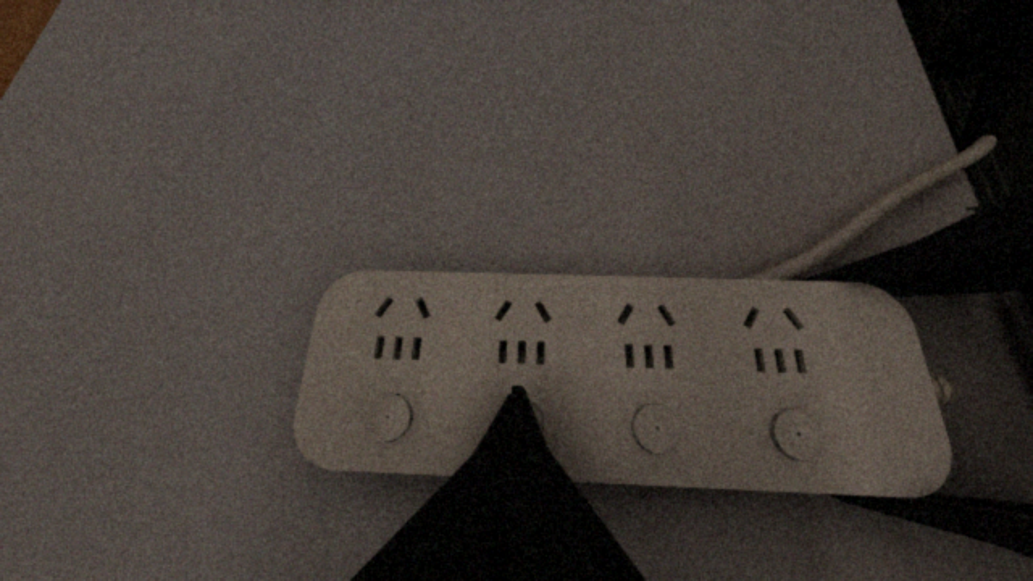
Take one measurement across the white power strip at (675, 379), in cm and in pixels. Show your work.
Physical size ≈ 21.9 cm
Edge pixels: (305, 362), (960, 393)
Apparent size = √((960 - 305)² + (393 - 362)²) = 656 px
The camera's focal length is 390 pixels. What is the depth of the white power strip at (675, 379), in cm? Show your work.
Distance from the camera = focal length · physical size / apparent size = 390 · 21.9 / 656 = 13.0 cm
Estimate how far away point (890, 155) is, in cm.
18.5
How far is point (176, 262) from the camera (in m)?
0.179
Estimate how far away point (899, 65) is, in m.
0.203
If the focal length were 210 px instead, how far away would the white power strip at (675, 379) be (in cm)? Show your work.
Distance from the camera = focal length · physical size / apparent size = 210 · 21.9 / 656 = 7.0 cm
